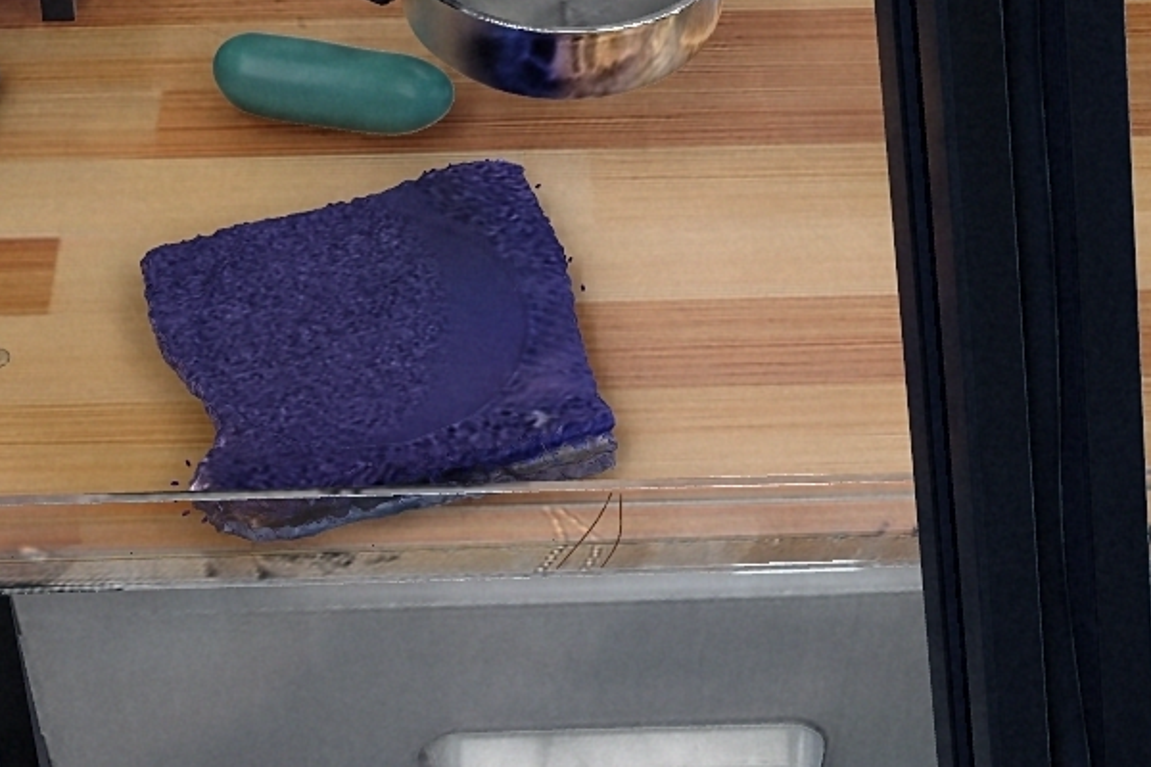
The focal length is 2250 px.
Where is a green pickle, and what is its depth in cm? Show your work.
Location: (328, 69)
Edges: (212, 68), (452, 102)
Apparent size = √((452 - 212)² + (102 - 68)²) = 242 px
Actual size ≈ 7.0 cm
Depth = focal length × actual size / apparent size = 2250 × 7.0 / 242 = 65.1 cm
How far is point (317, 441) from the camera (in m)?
0.548
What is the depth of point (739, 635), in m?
0.613
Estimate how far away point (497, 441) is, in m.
0.545
